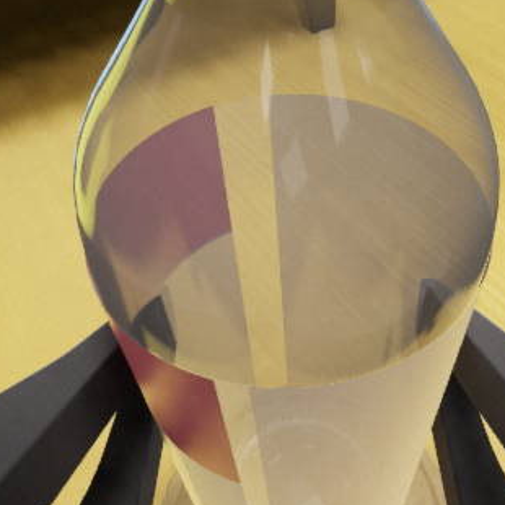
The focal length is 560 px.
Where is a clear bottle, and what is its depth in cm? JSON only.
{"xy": [250, 320], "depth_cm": 5.3}
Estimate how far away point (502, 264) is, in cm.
25.0
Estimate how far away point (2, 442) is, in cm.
6.1
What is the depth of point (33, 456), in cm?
6.1
